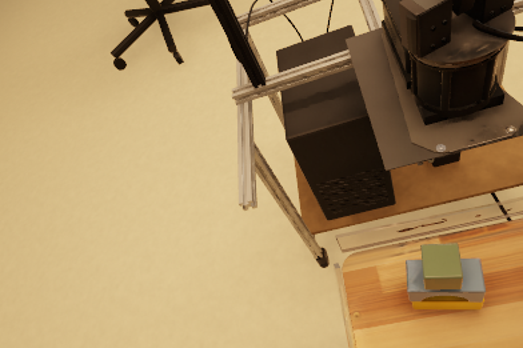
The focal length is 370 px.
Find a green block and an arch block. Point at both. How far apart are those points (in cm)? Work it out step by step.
Green block: at (436, 263), depth ≈ 29.0 cm
Arch block: at (471, 286), depth ≈ 30.2 cm
Offset across the image ≈ 3.8 cm
Depth offset = 30.2 − 29.0 = 1.2 cm
Distance = √(offset across the image² + depth offset²) = √(3.8² + 1.2²) = 4.0 cm
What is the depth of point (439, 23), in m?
0.34
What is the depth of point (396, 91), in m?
0.48
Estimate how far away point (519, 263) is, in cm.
35.5
